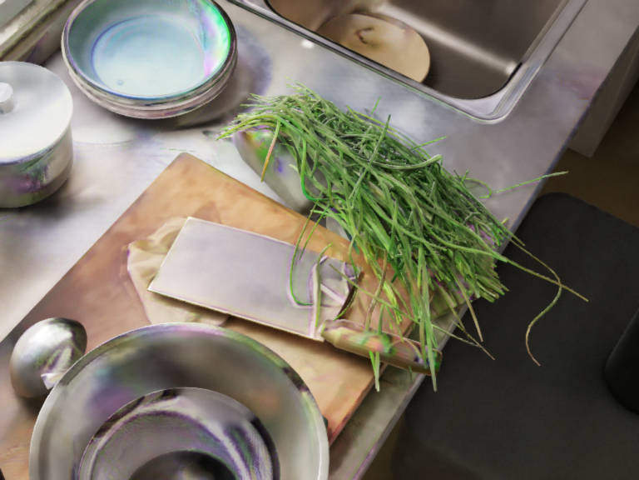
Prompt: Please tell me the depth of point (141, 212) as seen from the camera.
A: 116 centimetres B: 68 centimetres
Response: A

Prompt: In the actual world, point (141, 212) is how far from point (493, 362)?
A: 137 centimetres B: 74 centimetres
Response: B

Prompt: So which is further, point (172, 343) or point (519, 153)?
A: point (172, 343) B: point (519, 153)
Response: B

